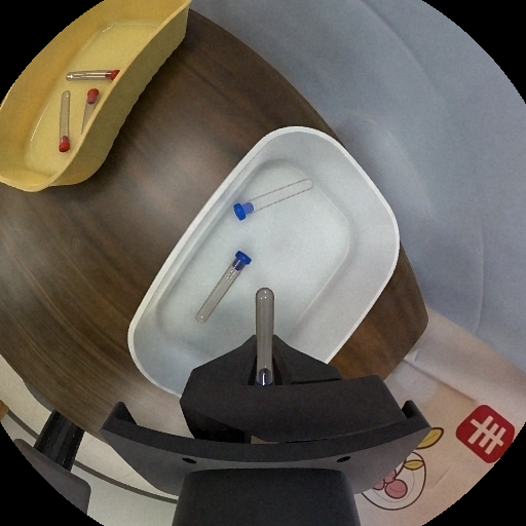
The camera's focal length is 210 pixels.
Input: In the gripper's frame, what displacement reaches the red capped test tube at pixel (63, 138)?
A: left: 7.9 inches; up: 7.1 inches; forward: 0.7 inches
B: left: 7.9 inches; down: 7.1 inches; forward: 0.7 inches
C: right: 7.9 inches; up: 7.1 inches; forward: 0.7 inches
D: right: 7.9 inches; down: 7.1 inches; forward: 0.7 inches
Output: A
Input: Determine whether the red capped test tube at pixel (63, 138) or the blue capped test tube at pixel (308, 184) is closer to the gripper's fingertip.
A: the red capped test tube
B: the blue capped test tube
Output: B
